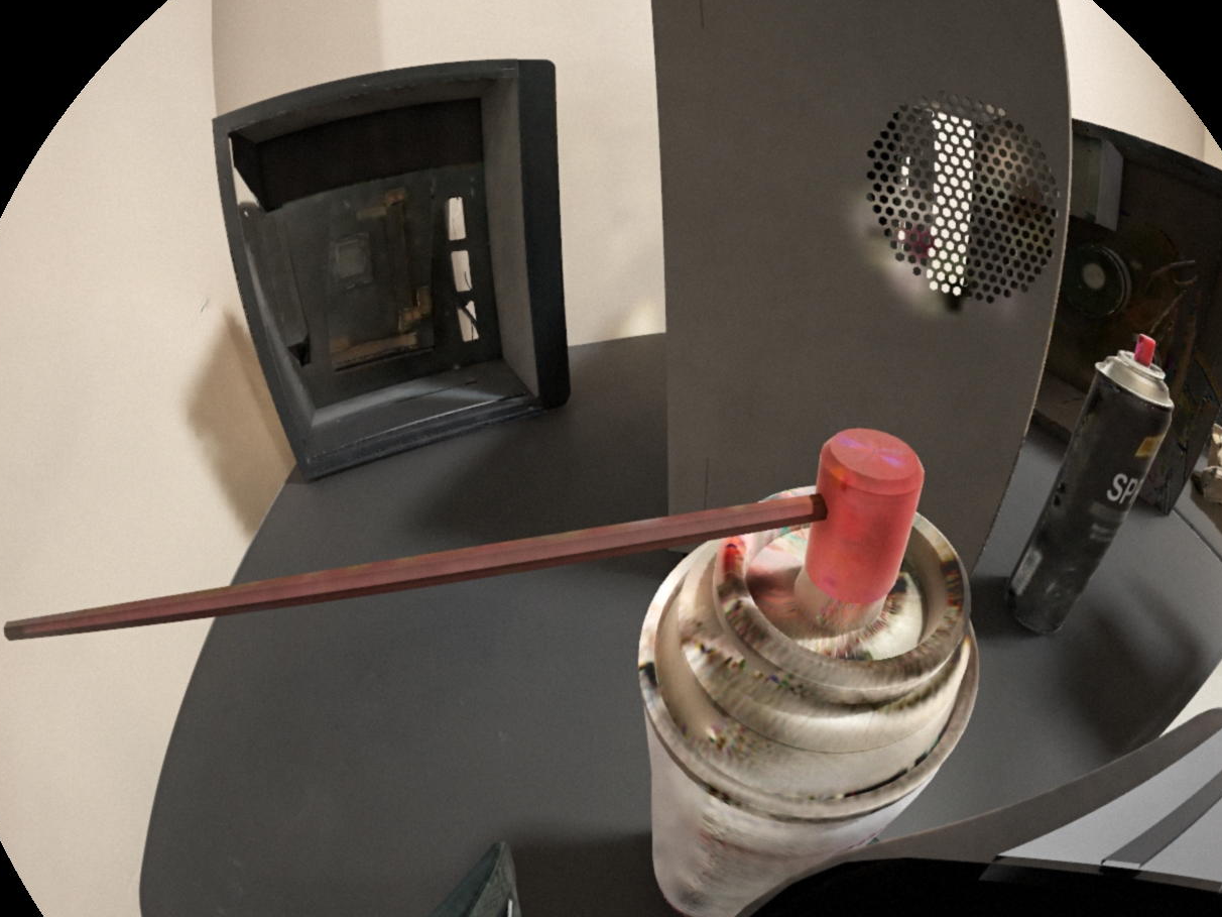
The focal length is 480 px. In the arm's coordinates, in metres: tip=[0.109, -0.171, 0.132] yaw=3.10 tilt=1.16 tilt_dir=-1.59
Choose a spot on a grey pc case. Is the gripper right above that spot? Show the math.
Grey pc case: at (764, 253)
Where the gripper would land: (672, 901)
Gap right in the picture ≈ 0.047 m
Gap up in the picture ≈ 0.181 m
Picture right, in the arm's axes = (cos(yaw), sin(yaw)) = (cos(3.10), sin(3.10)) = (-0.999, 0.042)
Picture up, in the arm's axes = (-sin(yaw), cos(yaw)) = (-0.042, -0.999)
Move = gap right × picture right + gap up × picture up = 0.047 × (-0.999, 0.042) + 0.181 × (-0.042, -0.999) = (-0.055, -0.179) m
Target = tip + move = (0.109, -0.171) + (-0.055, -0.179) = (0.054, -0.350) m
Length of the move = √((-0.055)² + (-0.179)²) = 0.187 m
Lined up (within 0.02 m)? 0.187 ≥ 0.02, so no
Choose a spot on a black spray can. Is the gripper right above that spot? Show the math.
Black spray can: at (1123, 441)
Where the gripper would land: (672, 901)
Gap right in the picture ≈ 0.231 m
Gap up in the picture ≈ 0.118 m
Picture right, in the arm's axes = (cos(yaw), sin(yaw)) = (cos(3.10), sin(3.10)) = (-0.999, 0.042)
Picture up, in the arm's axes = (-sin(yaw), cos(yaw)) = (-0.042, -0.999)
Move = gap right × picture right + gap up × picture up = 0.231 × (-0.999, 0.042) + 0.118 × (-0.042, -0.999) = (-0.236, -0.108) m
Target = tip + move = (0.109, -0.171) + (-0.236, -0.108) = (-0.127, -0.279) m
Length of the move = √((-0.236)² + (-0.108)²) = 0.260 m
Lined up (within 0.02 m)? 0.260 ≥ 0.02, so no
